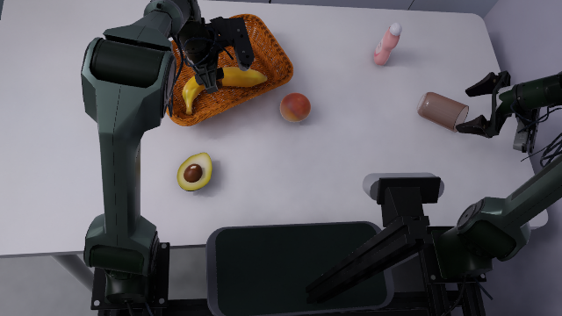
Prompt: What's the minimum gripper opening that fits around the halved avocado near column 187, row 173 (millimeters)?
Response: 73 mm

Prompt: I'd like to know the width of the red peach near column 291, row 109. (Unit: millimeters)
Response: 65 mm

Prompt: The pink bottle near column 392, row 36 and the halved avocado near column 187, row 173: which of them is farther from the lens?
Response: the pink bottle

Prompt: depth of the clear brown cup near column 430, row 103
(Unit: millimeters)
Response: 1079 mm

